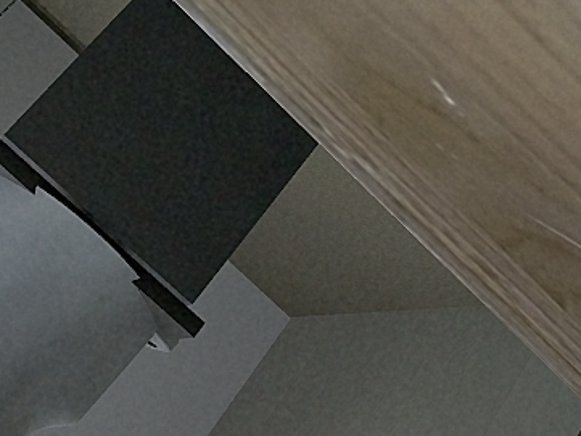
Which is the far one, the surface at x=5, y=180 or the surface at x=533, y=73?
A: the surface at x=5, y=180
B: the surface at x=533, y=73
A
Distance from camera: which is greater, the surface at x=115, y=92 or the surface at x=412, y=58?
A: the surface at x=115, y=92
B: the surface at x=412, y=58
A
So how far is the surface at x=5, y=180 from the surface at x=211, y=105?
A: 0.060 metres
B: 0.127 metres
B
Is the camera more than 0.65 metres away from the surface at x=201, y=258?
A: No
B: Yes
A
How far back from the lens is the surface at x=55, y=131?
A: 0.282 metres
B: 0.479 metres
B
